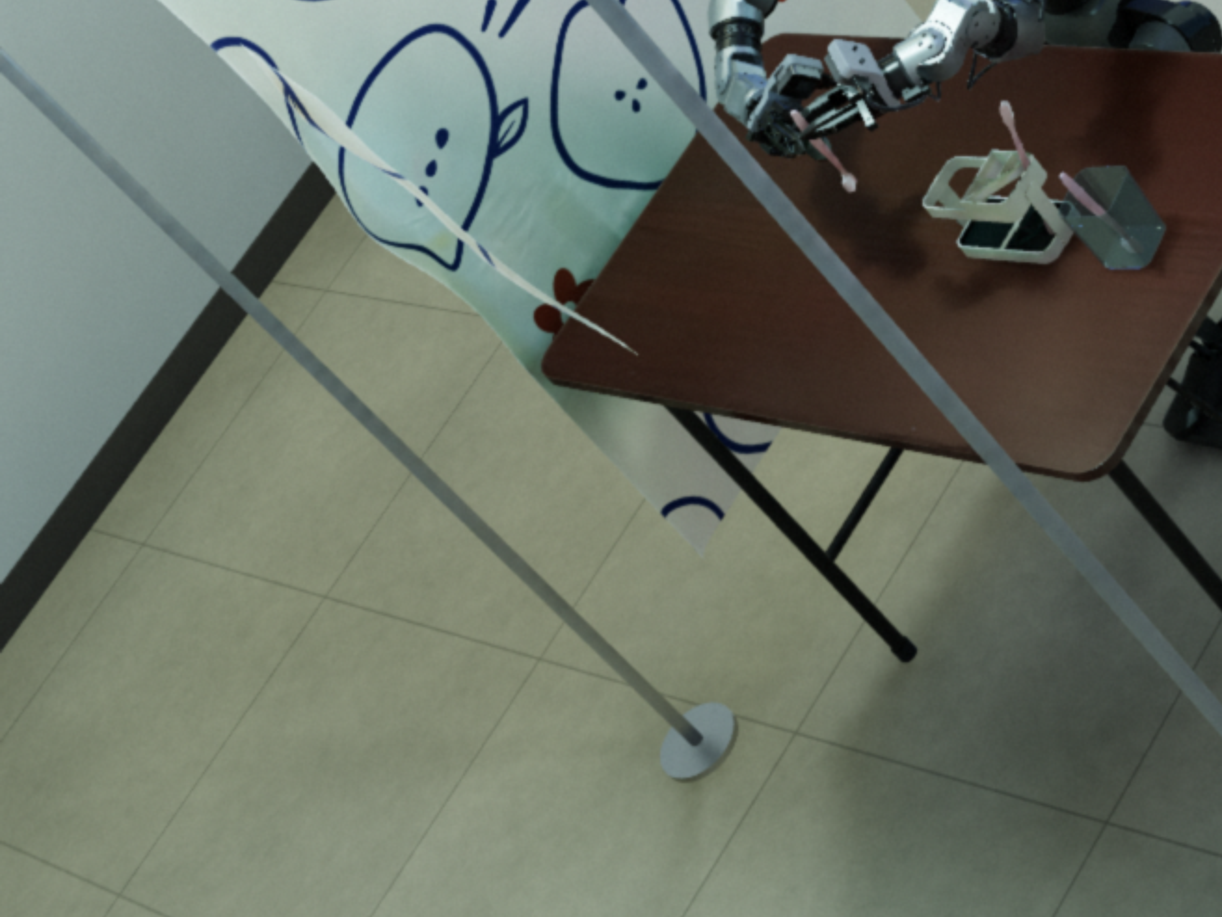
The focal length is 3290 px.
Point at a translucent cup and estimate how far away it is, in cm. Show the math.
Position in the image: (1124, 239)
Opposite edges: (1077, 174), (1151, 258)
Span in pixels = √((1151 - 1077)² + (258 - 174)²) = 112 px
Physical span ≈ 12.8 cm
Depth = focal length × physical span / span in pixels = 3290 × 12.8 / 112 = 376.0 cm
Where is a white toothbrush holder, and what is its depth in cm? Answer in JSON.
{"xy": [981, 239], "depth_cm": 392.0}
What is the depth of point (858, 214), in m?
4.118
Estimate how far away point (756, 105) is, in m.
3.916
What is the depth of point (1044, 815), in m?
4.308
